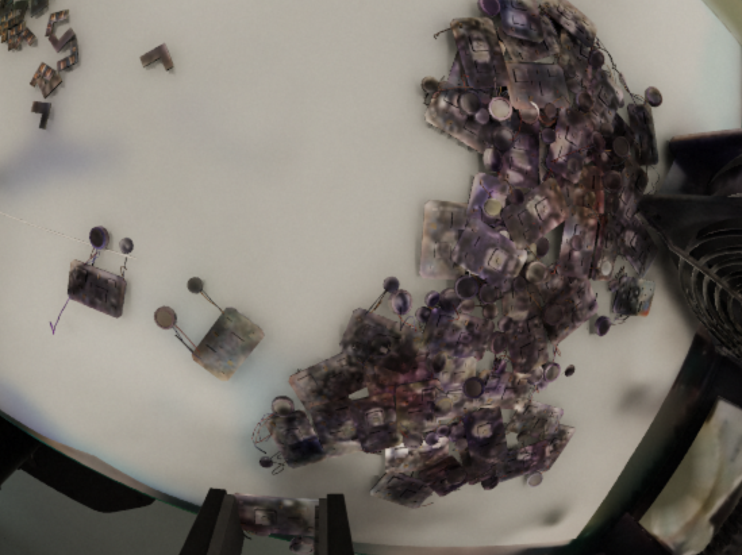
(1) Report the horizontal and vertical correction that brings the gripper in line with the electronic component near [652, 95].
Solution: Right by 13.6 centimeters; up by 13.0 centimeters.
(2) what's the forward distance to the electronic component near [652, 95] from the fingertips along the approach axis
Solution: Around 3.3 centimeters.
